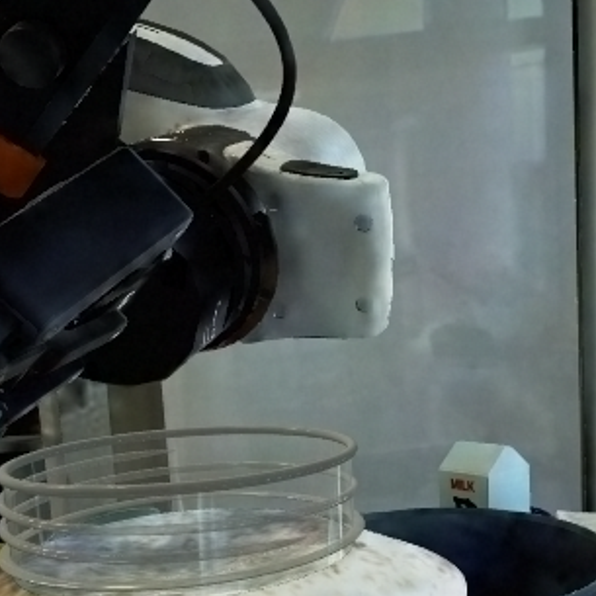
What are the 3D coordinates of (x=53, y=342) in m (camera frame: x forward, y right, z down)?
(0.245, -0.066, 0.013)

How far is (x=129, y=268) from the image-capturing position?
0.240 metres

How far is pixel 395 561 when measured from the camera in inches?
7.70

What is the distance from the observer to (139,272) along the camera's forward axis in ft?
0.903

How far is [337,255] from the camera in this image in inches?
13.27

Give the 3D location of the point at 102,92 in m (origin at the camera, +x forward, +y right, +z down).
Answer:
(0.340, -0.070, -0.074)

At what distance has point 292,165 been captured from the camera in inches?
13.61

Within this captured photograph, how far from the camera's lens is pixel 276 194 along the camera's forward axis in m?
0.340

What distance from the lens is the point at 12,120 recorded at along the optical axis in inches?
13.58

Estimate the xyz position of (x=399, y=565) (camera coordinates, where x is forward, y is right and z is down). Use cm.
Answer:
(19.4, 2.4, 6.3)

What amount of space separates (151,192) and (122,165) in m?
0.010

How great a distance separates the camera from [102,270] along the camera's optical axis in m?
0.229

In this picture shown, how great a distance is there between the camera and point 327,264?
13.37 inches
